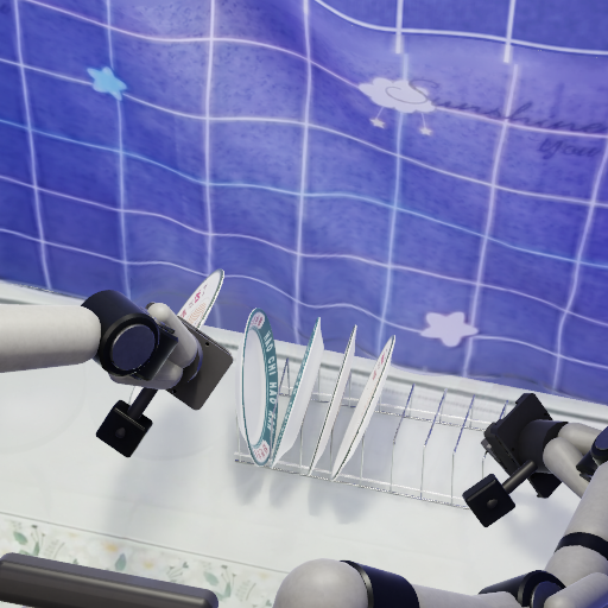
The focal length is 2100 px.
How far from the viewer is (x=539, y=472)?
2262 mm

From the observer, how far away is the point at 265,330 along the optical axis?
8.047 feet

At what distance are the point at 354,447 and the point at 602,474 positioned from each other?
344mm

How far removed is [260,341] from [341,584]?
2.494 ft

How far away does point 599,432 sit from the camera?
2214 millimetres

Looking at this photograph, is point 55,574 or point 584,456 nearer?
point 55,574

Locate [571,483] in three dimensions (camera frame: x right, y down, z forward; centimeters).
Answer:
(28.0, 18.8, 218.9)

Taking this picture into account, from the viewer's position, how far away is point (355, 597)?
67.73 inches

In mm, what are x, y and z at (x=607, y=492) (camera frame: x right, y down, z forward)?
(299, 185, 2063)

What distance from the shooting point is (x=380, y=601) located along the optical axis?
1.736 m

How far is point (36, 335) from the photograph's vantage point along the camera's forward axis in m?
1.832

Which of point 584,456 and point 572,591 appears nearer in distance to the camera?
point 572,591

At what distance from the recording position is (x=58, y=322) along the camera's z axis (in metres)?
1.851

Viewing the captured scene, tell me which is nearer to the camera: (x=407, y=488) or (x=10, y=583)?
(x=10, y=583)

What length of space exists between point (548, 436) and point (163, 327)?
1.606 feet

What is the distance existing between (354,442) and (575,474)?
26.0cm

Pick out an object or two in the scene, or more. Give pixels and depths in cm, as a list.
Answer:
- green rimmed white plate (265,374): 247.4 cm
- orange sunburst plate (201,310): 224.8 cm

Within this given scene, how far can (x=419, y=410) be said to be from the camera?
2.475 m
